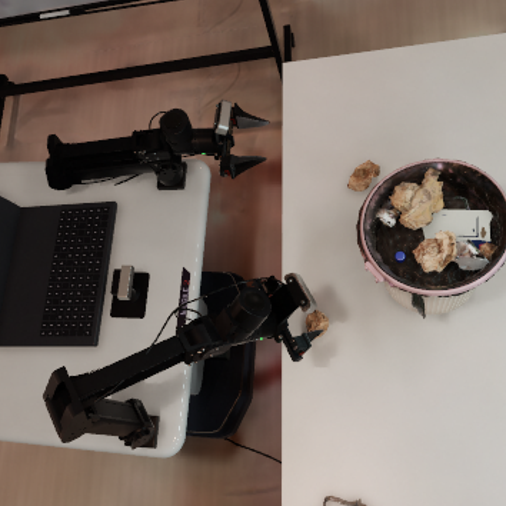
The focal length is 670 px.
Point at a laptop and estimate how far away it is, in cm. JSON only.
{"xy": [5, 265], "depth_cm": 163.0}
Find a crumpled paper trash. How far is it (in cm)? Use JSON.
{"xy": [430, 260], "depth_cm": 112.7}
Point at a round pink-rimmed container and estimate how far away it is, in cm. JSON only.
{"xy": [373, 266], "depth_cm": 116.3}
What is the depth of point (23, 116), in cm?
279.5
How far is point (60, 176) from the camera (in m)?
1.539
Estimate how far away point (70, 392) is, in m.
1.033
